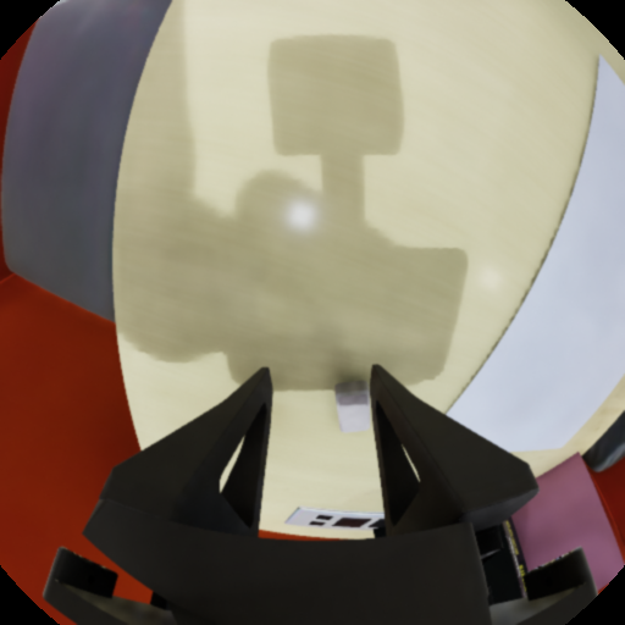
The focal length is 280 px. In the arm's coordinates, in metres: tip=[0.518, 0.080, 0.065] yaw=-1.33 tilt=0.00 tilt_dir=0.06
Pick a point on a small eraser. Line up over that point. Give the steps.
Small eraser: pixel (349, 416)
Where the gripper would land: (320, 351)
Offset right in the image ≈ 0.014 m
Offset up in the image ≈ -0.035 m
Image right, in the arm's axes = (cos(yaw), sin(yaw)) = (cos(-1.33), sin(-1.33)) = (0.238, -0.971)
Image up, in the arm's axes = (-sin(yaw), cos(yaw)) = (0.971, 0.238)
Move = offset right × image right + offset up × image up = 0.014 × (0.238, -0.971) + (-0.035) × (0.971, 0.238) = (-0.031, -0.022) m
Target = tip + move = (0.518, 0.080) + (-0.031, -0.022) = (0.487, 0.058) m
Length of the move = √((-0.031)² + (-0.022)²) = 0.038 m
Lined up already (within 0.02 m)? 0.038 ≥ 0.02, so no
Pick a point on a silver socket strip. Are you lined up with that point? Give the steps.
Silver socket strip: pixel (307, 513)
Where the gripper would land: (320, 351)
Offset right in the image ≈ -0.020 m
Offset up in the image ≈ -0.211 m
Image right, in the arm's axes = (cos(yaw), sin(yaw)) = (cos(-1.33), sin(-1.33)) = (0.238, -0.971)
Image up, in the arm's axes = (-sin(yaw), cos(yaw)) = (0.971, 0.238)
Move = offset right × image right + offset up × image up = -0.020 × (0.238, -0.971) + (-0.211) × (0.971, 0.238) = (-0.210, -0.031) m
Target = tip + move = (0.518, 0.080) + (-0.210, -0.031) = (0.308, 0.049) m
Length of the move = √((-0.210)² + (-0.031)²) = 0.212 m
Lined up (within 0.02 m)? 0.212 ≥ 0.02, so no
